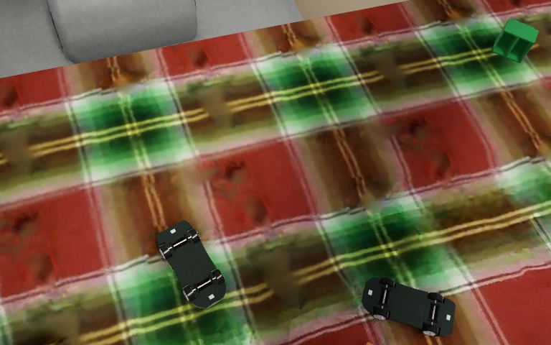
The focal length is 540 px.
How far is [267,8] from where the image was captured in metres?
0.881

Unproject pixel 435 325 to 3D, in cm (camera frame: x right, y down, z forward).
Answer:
(10.8, 10.3, 36.9)

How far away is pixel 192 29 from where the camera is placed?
805 mm

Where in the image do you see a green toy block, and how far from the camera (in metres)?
(518, 36), 0.489 metres

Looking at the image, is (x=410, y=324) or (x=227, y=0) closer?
(x=410, y=324)

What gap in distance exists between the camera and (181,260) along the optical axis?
1.238 ft

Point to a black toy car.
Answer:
(376,292)

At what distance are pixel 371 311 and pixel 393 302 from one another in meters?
0.017

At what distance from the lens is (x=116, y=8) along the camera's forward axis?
0.745 meters

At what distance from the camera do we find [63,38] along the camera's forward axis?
2.446 feet

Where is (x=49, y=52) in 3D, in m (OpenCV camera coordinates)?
(-0.331, -0.176, 0.799)

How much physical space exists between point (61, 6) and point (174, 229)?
0.477m

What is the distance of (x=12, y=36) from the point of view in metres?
0.808

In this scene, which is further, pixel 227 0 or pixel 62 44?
pixel 227 0

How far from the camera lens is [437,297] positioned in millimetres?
376

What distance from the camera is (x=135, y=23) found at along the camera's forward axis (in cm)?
76.2

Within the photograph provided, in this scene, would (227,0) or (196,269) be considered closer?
(196,269)

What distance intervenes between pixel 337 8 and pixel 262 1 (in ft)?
1.348

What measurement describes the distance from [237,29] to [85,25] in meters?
0.229
